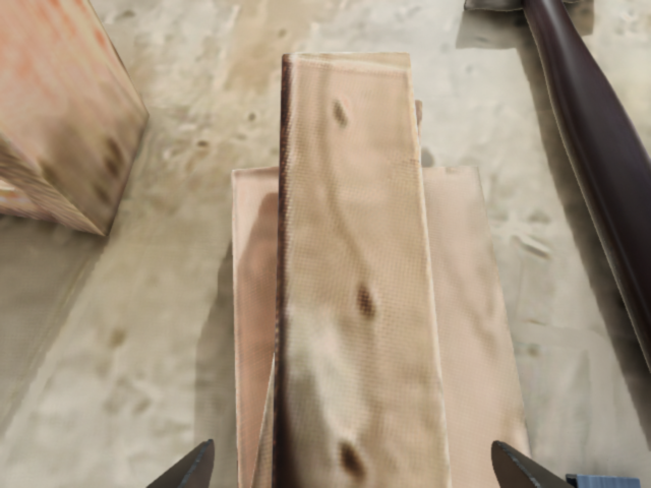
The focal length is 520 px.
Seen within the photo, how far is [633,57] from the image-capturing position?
302 millimetres

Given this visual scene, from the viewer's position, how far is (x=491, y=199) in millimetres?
267

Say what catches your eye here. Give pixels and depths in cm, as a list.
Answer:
- light wood block (330, 171): 16.7 cm

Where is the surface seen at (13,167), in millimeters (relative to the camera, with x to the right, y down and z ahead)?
(-117, -29, 195)

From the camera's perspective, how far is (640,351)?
0.237 metres

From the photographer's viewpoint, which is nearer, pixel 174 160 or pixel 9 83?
pixel 9 83

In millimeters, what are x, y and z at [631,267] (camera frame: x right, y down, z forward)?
(136, 11, 233)

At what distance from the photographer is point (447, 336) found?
193mm

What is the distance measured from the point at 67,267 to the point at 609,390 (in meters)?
0.257

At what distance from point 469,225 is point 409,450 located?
0.339ft

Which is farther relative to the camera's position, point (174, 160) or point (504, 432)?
point (174, 160)

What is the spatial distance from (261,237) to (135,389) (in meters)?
0.092

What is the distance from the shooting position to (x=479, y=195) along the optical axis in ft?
0.705

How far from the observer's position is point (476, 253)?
0.673 ft

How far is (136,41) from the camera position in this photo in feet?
1.009

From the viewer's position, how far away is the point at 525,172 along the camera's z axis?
0.273 meters

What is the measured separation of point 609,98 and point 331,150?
0.178 meters

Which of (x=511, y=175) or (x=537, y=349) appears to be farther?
(x=511, y=175)
